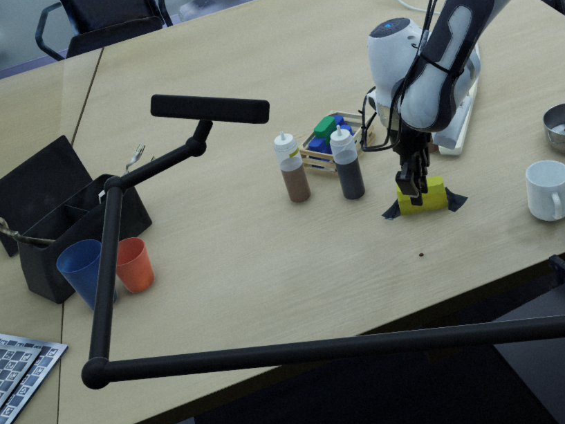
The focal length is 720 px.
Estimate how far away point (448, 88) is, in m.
1.026
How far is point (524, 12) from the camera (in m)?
2.028
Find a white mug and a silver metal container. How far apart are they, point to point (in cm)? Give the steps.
White mug: at (554, 180), depth ~ 135.3 cm
Silver metal container: at (561, 140), depth ~ 146.1 cm
Offset across the image ~ 8.3 cm
Depth offset = 146.1 - 135.3 = 10.8 cm
Straight-line distance = sqrt(offset across the image**2 + depth offset**2) = sqrt(8.3**2 + 10.8**2) = 13.6 cm
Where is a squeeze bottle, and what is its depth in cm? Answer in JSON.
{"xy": [354, 184], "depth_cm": 147.0}
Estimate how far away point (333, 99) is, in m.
1.848
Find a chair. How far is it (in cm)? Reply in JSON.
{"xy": [166, 16], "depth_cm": 302.7}
